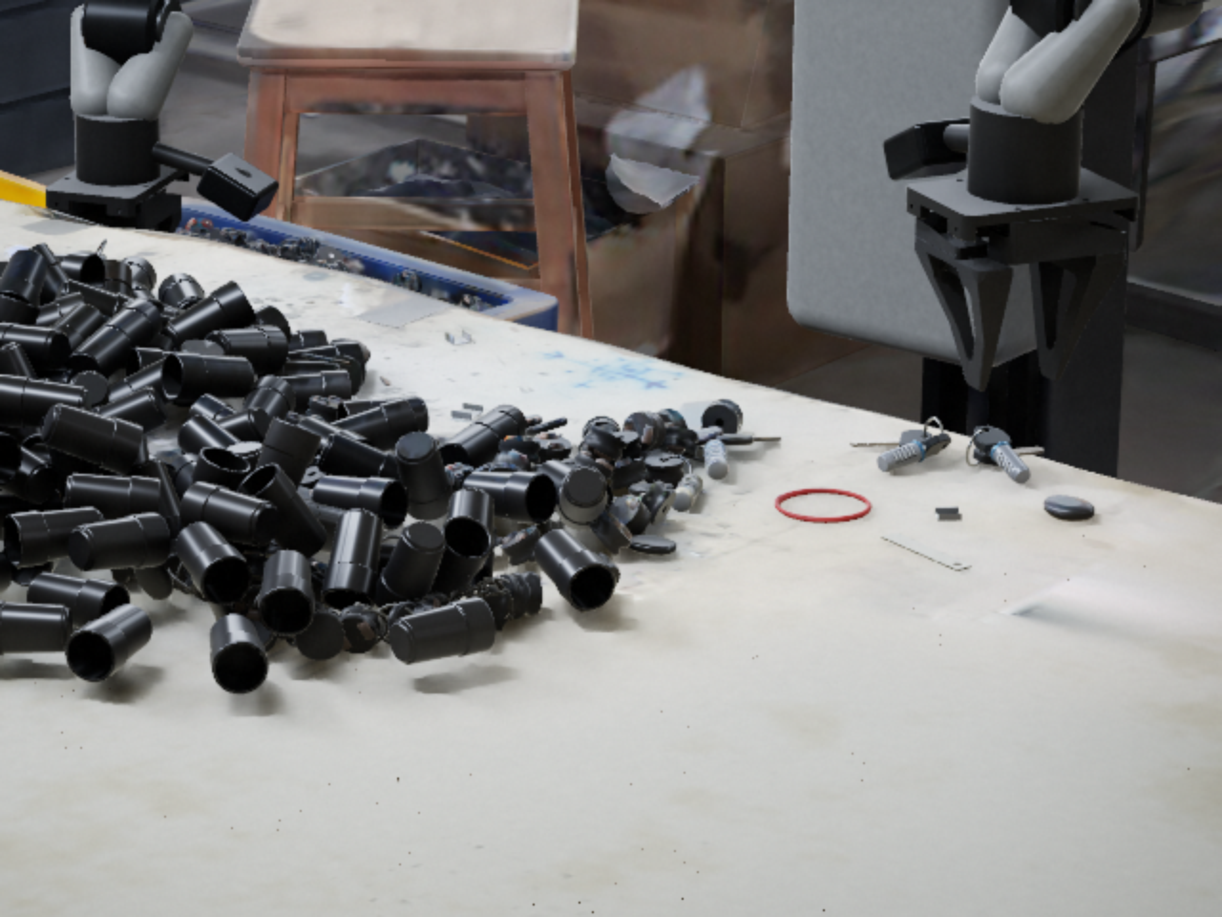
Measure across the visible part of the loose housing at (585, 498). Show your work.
Real size ≈ 2.6 cm
Endpoints: (557, 498), (609, 498)
Apparent size = 609 − 557 = 52 px
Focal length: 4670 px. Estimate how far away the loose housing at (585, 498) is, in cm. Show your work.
Depth = focal length × real size / apparent size = 4670 × 2.6 / 52 = 233.5 cm
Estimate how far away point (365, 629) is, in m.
2.143
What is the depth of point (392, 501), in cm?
229.3
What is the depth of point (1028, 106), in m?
2.301
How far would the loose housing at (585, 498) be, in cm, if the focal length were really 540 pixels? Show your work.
Depth = focal length × real size / apparent size = 540 × 2.6 / 52 = 27.0 cm
